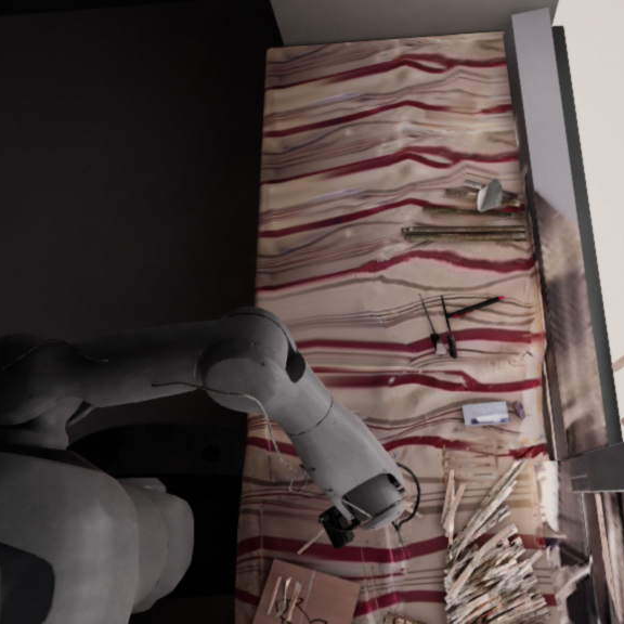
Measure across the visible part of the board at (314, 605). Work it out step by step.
True size ≈ 18.1 cm
Opposite edges: (263, 590), (352, 617)
Size in the image = √((352 - 263)² + (617 - 590)²) = 93 px
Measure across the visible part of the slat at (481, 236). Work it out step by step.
True size ≈ 26.1 cm
Opposite edges: (411, 238), (526, 235)
Size in the image = √((526 - 411)² + (238 - 235)²) = 115 px
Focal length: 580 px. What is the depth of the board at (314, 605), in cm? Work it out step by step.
Distance = focal length × true size / size in the image = 580 × 18.1 / 93 = 112.9 cm
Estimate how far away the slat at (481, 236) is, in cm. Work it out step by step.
Distance = focal length × true size / size in the image = 580 × 26.1 / 115 = 131.6 cm
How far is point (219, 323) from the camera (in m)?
0.731
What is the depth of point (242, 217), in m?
2.242
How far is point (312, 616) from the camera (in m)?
1.122
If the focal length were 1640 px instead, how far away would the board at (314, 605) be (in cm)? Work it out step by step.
Distance = focal length × true size / size in the image = 1640 × 18.1 / 93 = 319.2 cm
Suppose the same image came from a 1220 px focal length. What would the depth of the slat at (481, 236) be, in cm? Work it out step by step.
Distance = focal length × true size / size in the image = 1220 × 26.1 / 115 = 276.9 cm
